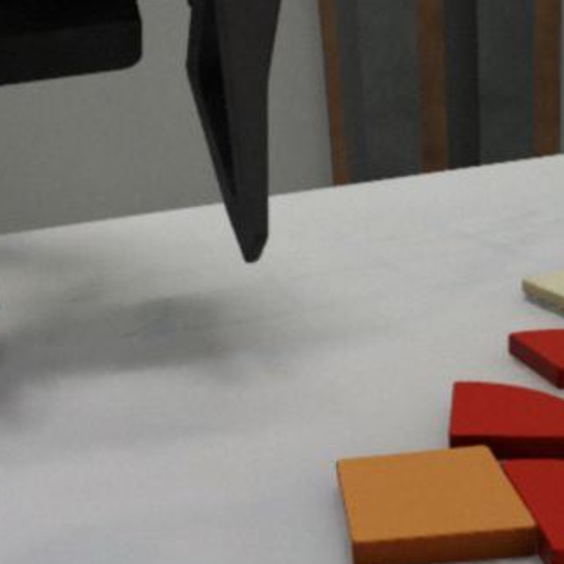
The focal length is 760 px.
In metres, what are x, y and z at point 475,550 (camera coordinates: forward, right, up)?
(0.101, 0.026, -0.036)

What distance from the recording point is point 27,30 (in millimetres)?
198

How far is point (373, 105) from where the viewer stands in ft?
2.066

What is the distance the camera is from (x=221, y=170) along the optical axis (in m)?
0.189

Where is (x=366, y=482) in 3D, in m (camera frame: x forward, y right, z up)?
(0.116, 0.013, -0.031)

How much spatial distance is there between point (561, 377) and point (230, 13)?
0.100 m

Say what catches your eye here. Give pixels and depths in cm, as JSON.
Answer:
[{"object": "orange square tile", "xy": [391, 529], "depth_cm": 10.3}]

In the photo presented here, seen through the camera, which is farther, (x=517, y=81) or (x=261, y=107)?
(x=517, y=81)

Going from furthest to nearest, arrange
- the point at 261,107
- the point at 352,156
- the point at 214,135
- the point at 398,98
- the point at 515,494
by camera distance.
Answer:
the point at 352,156 > the point at 398,98 > the point at 214,135 > the point at 261,107 > the point at 515,494

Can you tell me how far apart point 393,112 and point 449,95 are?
0.319 ft

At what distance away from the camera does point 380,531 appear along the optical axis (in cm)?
10.3

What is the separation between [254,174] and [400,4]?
49.7cm

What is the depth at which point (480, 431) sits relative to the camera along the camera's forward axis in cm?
12.9

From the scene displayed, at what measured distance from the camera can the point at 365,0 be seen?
611mm

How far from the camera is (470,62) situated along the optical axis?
2.135 ft

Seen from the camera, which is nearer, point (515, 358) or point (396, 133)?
point (515, 358)

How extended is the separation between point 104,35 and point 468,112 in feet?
1.666

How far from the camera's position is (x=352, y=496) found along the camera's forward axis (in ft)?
0.369
